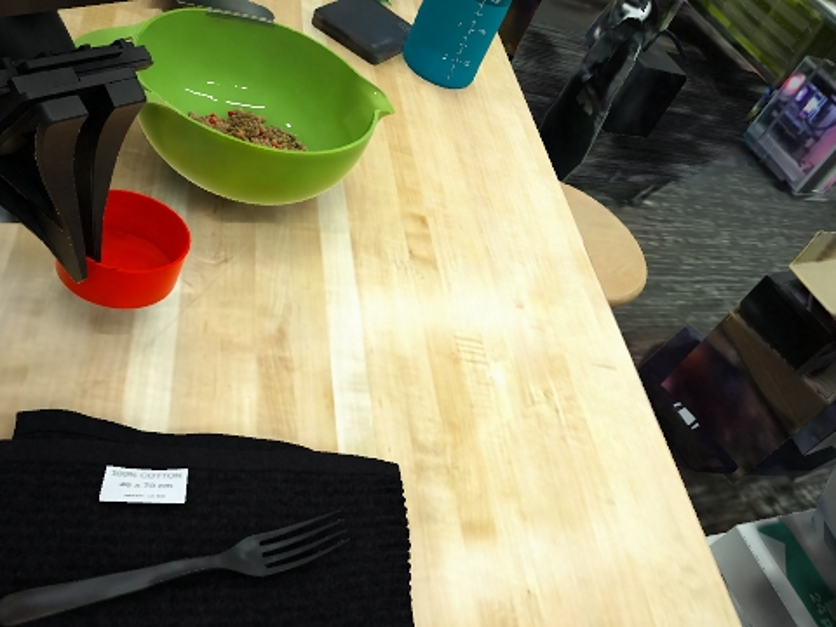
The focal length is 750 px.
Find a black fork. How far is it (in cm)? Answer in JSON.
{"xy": [18, 608], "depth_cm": 32.6}
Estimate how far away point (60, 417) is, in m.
0.413
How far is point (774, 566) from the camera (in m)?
1.621
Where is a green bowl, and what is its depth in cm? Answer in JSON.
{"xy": [345, 105], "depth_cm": 66.4}
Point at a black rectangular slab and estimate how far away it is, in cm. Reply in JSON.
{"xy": [385, 30], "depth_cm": 89.3}
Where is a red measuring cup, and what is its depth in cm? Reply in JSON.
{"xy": [138, 249], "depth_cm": 48.9}
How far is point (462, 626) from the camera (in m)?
0.447
